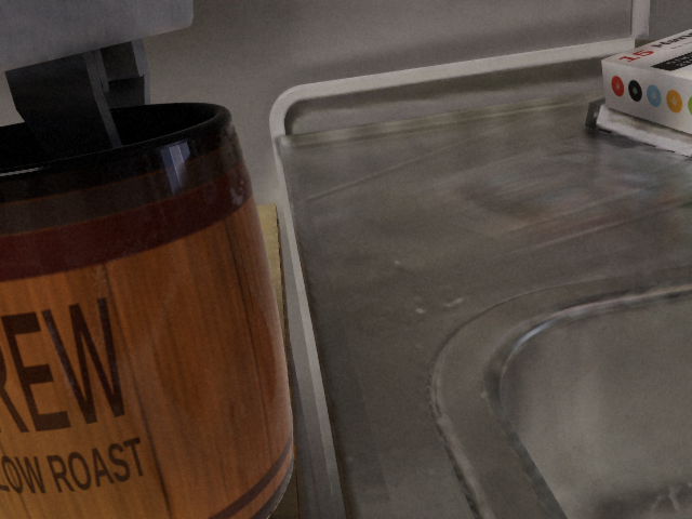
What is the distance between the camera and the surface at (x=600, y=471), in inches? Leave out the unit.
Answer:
16.0
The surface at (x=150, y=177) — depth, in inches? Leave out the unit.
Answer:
5.4
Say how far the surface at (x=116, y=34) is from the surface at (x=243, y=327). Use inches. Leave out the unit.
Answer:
3.3
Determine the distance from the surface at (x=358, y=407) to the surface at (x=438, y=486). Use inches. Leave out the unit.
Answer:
2.5
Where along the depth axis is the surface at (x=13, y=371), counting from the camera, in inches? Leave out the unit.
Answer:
5.4
